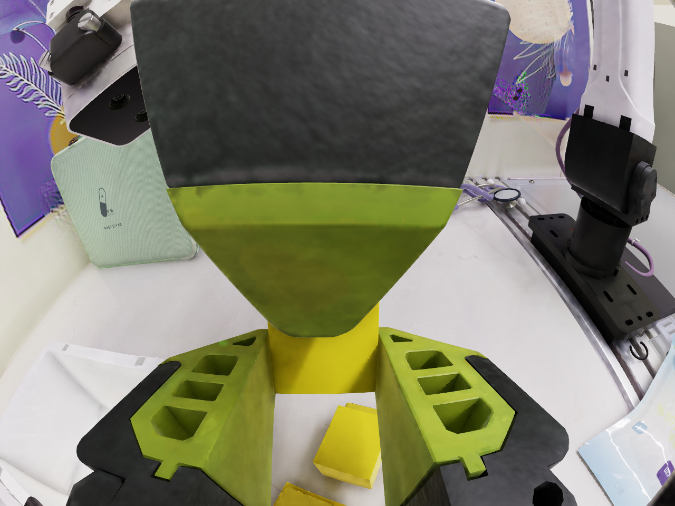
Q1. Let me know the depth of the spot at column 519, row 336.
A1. It's about 20.7 cm away.

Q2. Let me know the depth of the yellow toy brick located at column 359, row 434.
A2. It's about 13.8 cm away.

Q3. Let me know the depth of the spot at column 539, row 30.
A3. It's about 33.2 cm away.

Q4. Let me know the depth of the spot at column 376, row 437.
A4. It's about 13.5 cm away.

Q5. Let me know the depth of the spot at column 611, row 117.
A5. It's about 13.8 cm away.

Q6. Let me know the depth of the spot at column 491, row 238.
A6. It's about 33.1 cm away.

